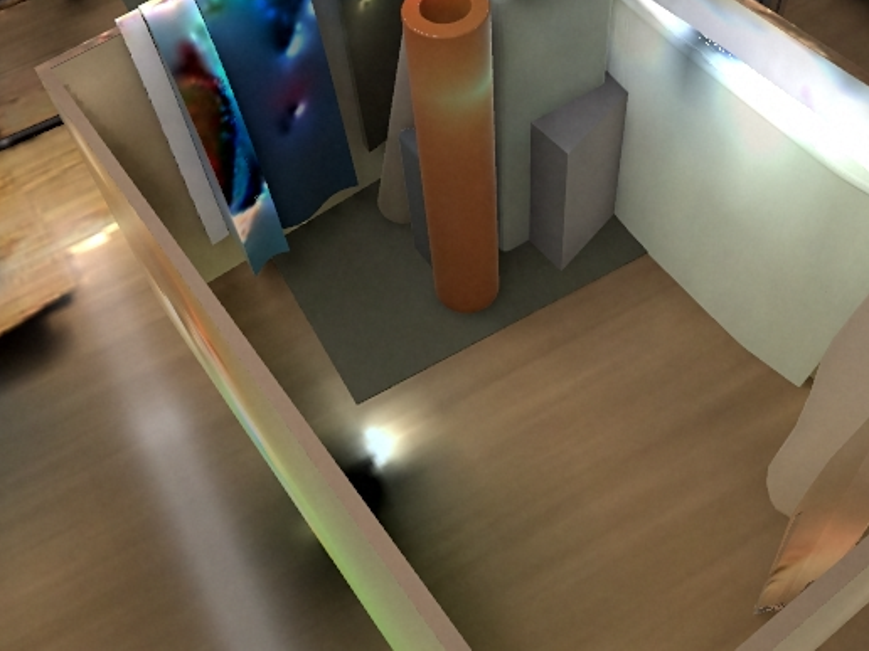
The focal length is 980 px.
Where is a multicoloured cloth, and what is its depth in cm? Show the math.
Position in the image: (229, 143)
Endpoints: (194, 140), (242, 121)
Apparent span = sqrt((242 - 194)^2 + (140 - 121)^2) = 52 px
True span: about 7.1 cm
Distance from the camera = focal length * true span / apparent span = 980 * 7.1 / 52 = 133.8 cm
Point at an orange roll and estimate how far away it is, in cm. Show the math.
Position in the image: (465, 201)
Endpoints: (417, 149), (495, 143)
Apparent span = sqrt((495 - 417)^2 + (149 - 143)^2) = 78 px
True span: about 10.2 cm
Distance from the camera = focal length * true span / apparent span = 980 * 10.2 / 78 = 128.2 cm
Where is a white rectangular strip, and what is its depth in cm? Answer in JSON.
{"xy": [149, 59], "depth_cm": 127.7}
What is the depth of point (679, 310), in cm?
153.9
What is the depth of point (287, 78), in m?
1.38
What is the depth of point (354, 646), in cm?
128.5
